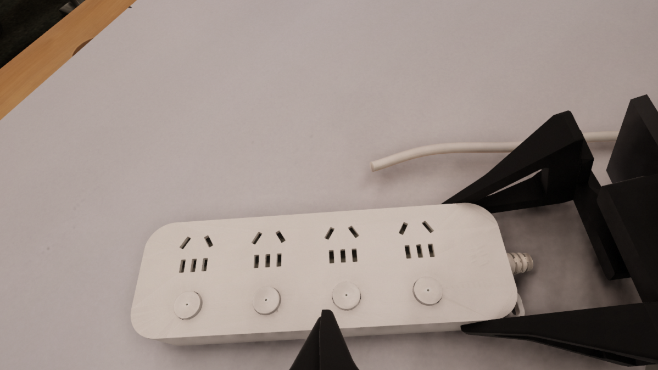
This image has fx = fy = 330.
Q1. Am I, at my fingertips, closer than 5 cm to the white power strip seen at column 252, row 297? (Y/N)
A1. N

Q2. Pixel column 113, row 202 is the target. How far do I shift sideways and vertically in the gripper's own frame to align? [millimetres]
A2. left: 162 mm, then down: 17 mm

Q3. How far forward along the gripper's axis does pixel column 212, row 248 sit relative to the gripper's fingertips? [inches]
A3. 3.1 in

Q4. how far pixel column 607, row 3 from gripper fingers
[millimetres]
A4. 406 mm

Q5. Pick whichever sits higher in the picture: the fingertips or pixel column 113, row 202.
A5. pixel column 113, row 202

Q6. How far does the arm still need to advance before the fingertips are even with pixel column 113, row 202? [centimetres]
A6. 14.0 cm

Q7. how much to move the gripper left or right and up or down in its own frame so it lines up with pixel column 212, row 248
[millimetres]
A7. left: 67 mm, then down: 18 mm

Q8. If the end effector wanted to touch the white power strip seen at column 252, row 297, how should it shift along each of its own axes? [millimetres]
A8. left: 40 mm, then down: 32 mm, then forward: 53 mm

